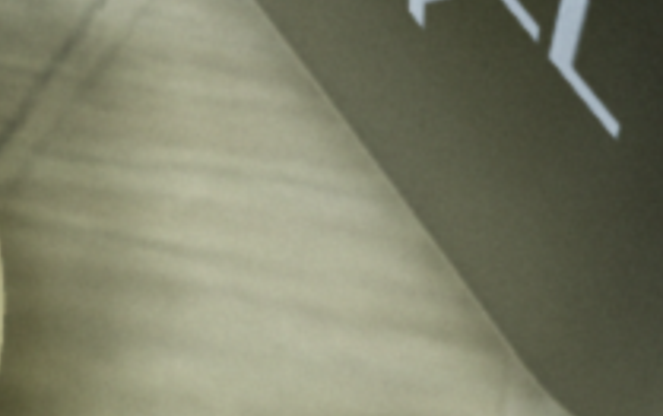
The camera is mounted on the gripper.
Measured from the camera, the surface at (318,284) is 0.27 m away.
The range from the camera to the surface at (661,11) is 0.14 m.
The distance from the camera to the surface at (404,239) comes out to 0.28 m.
